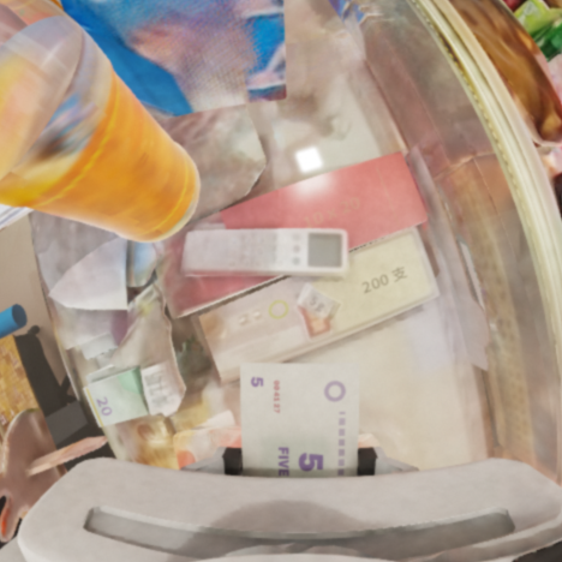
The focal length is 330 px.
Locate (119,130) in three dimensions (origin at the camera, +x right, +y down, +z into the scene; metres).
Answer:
(-0.055, -0.051, 0.094)

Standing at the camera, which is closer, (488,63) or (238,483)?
(238,483)

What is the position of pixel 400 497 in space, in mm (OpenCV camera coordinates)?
(42, 78, 93)

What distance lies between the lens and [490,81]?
19.4 cm

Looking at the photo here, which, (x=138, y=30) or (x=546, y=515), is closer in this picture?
(x=546, y=515)

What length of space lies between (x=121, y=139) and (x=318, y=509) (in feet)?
0.47

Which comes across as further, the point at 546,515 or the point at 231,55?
the point at 231,55

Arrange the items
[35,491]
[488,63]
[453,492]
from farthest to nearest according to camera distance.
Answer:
[488,63]
[35,491]
[453,492]

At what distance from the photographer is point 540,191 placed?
0.19 meters

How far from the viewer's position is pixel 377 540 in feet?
0.24

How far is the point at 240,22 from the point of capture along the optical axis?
0.12 metres

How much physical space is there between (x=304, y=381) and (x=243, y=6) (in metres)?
0.19

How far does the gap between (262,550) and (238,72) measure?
0.21m

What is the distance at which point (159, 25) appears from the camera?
0.11 meters

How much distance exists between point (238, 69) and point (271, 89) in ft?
0.11

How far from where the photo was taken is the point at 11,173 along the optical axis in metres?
0.06

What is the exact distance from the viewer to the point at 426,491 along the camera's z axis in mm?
94

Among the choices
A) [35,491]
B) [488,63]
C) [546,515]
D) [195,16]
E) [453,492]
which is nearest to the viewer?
[546,515]

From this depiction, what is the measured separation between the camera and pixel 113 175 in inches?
4.09

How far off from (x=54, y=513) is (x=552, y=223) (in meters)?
0.34

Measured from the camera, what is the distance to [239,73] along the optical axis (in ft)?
0.54

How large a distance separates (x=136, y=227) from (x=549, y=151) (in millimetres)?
476

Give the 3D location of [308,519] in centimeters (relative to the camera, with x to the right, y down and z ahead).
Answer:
(0.8, 7.8, 8.6)
